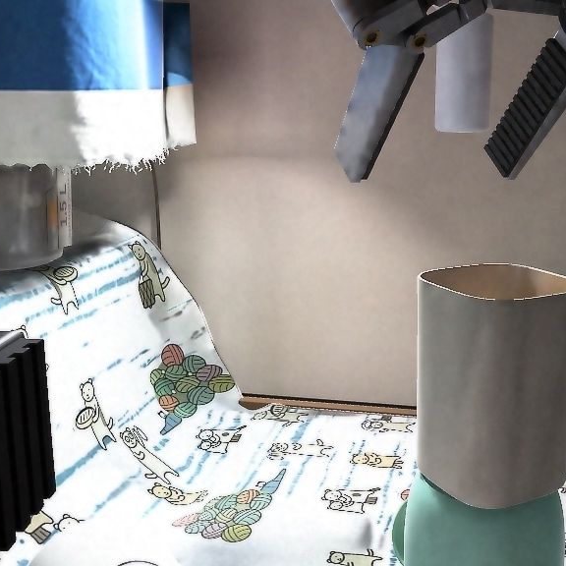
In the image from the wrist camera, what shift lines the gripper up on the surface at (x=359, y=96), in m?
About 0.007 metres to the right and 0.049 metres up.

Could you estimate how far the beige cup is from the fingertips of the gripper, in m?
It measures 0.254 metres.

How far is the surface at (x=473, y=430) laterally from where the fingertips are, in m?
Should be 0.061 metres to the right.

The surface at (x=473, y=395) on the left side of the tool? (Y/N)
N

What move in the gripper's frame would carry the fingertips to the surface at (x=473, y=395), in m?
Using the gripper's own axes, the move from the fingertips to the surface at (x=473, y=395) is 0.061 metres to the right, 0.084 metres down and 0.239 metres forward.

